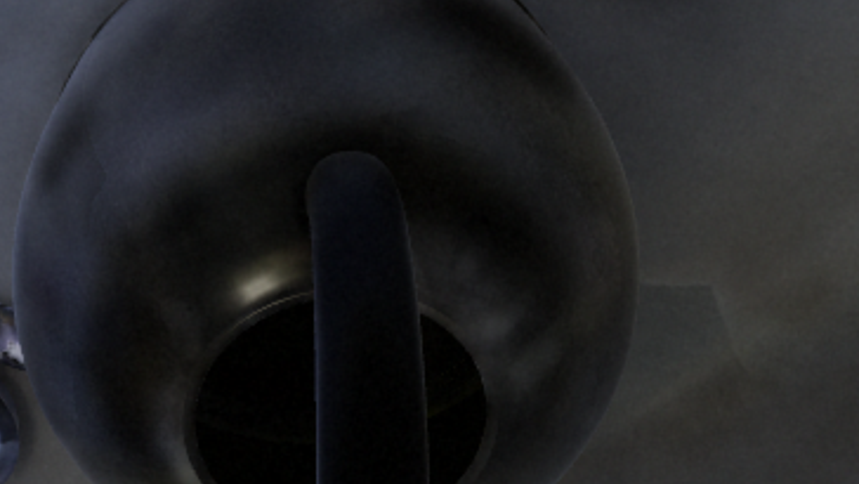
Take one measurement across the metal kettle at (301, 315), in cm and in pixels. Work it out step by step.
Real size ≈ 16.2 cm
Opposite edges: (28, 174), (576, 457)
Size in the image = √((576 - 28)² + (457 - 174)²) = 617 px
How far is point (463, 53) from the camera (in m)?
0.249
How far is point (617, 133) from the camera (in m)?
0.368
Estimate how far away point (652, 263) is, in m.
0.393
